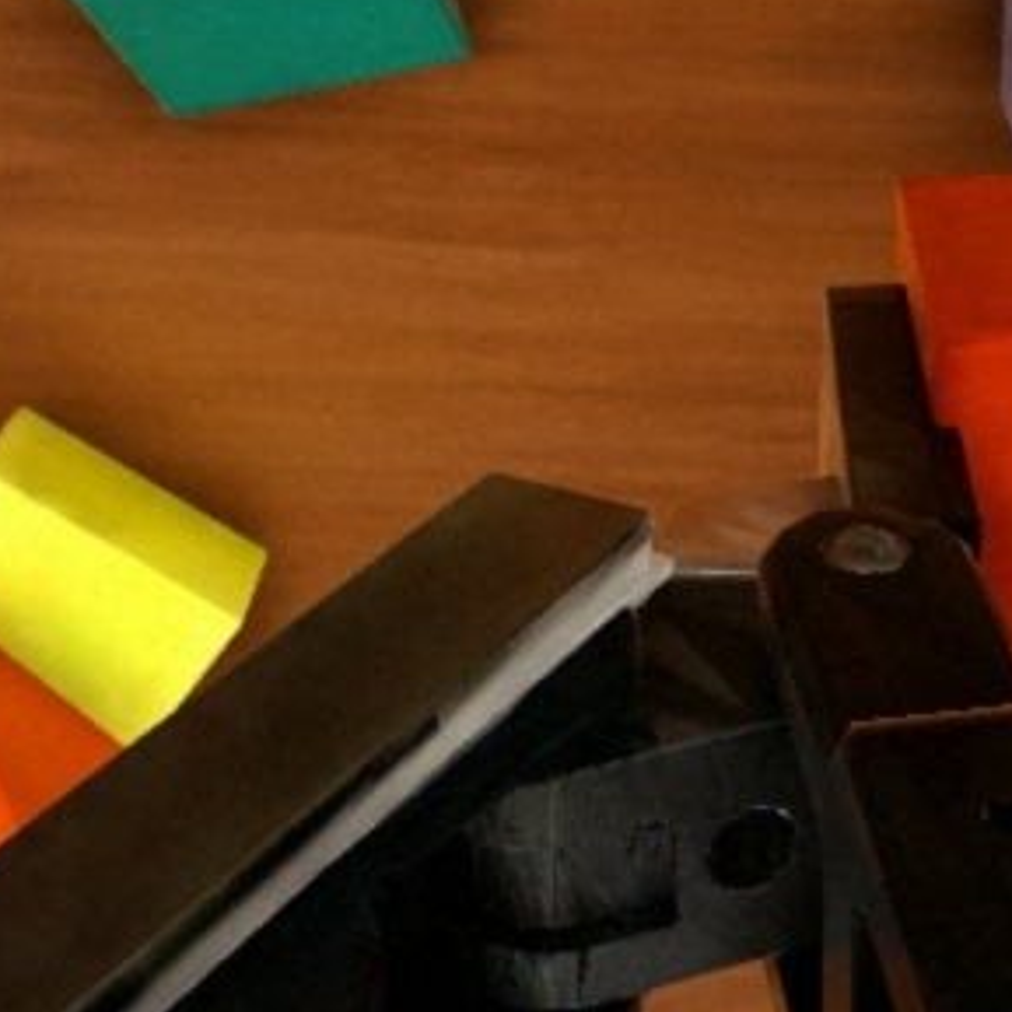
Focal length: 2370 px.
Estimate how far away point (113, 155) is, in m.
0.227
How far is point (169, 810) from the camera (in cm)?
9.9
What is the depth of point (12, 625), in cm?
23.1
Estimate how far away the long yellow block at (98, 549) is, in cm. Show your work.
Real span: about 2.2 cm
Edge pixels: (27, 668), (142, 476)
Apparent span = sqrt((142 - 27)^2 + (668 - 476)^2) = 224 px
Distance from the camera = focal length * real span / apparent span = 2370 * 2.2 / 224 = 23.3 cm
